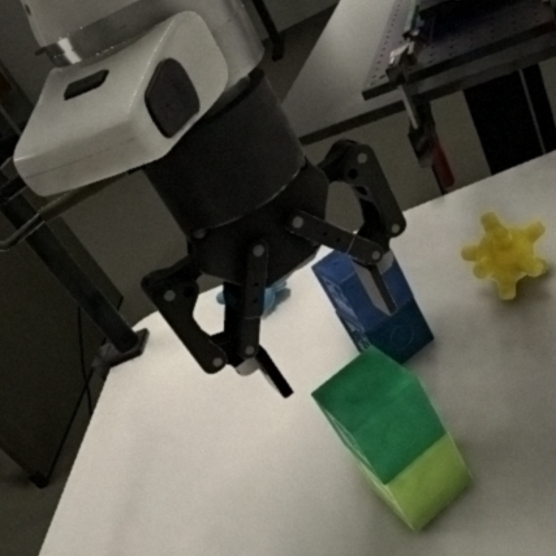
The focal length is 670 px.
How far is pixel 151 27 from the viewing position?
0.872 feet

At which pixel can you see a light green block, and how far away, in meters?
(443,479), 0.438 meters

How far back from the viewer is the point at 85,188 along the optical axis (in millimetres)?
315

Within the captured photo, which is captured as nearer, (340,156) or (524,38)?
(340,156)

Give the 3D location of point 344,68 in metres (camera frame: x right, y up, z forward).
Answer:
(0.099, 0.310, 0.990)

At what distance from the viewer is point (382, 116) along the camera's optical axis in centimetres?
79.8

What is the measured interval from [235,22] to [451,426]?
341 millimetres

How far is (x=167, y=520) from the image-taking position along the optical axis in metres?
0.568

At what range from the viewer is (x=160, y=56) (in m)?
0.255

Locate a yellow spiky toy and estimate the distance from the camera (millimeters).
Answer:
(507, 254), 556 millimeters

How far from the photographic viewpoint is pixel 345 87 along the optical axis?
914mm

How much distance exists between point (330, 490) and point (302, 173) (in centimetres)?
27.1

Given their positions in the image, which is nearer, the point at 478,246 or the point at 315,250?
the point at 315,250

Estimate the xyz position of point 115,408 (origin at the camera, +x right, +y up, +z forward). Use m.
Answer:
(-0.180, -0.145, 0.750)

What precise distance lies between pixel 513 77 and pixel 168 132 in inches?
26.24

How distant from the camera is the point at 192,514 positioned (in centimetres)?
55.9

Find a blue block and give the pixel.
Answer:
(399, 333)

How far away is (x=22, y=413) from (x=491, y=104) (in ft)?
5.049

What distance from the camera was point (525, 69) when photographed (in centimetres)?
144.3
